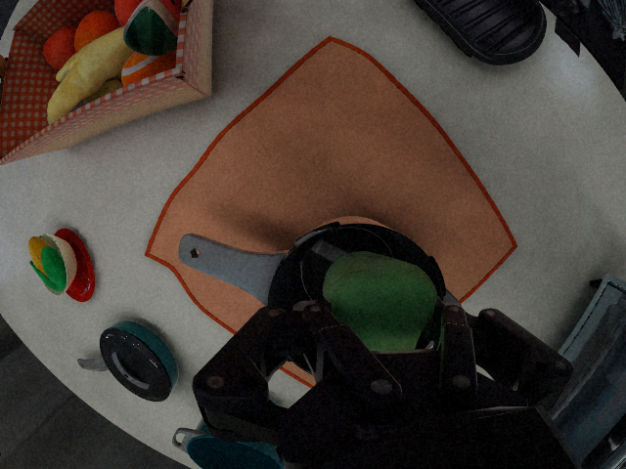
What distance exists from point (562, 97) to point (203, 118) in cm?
39.4

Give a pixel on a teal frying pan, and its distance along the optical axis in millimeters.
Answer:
(170, 361), 264 millimeters

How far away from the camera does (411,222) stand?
234 millimetres

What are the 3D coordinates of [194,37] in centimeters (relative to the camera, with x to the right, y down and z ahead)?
(-8.1, -13.4, 14.0)

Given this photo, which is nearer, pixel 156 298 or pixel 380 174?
pixel 380 174

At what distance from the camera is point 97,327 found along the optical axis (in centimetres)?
28.5

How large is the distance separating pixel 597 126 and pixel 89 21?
1.955 feet

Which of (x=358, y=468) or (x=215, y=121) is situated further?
(x=215, y=121)

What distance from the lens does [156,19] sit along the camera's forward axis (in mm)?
111

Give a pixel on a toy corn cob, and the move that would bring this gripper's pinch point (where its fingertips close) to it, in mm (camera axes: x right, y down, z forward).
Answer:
[51, 275], offset (-342, 11, 44)

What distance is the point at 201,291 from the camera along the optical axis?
258 millimetres

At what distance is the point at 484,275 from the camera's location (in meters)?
0.241

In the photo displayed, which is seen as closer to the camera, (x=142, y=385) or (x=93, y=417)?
(x=142, y=385)

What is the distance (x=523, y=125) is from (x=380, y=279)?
238 millimetres

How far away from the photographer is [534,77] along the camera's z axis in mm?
193

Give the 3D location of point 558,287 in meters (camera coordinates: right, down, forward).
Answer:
(0.308, 0.067, 0.241)

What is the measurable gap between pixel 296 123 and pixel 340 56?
0.075 meters

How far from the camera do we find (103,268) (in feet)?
0.864

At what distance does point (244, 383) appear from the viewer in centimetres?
7.5
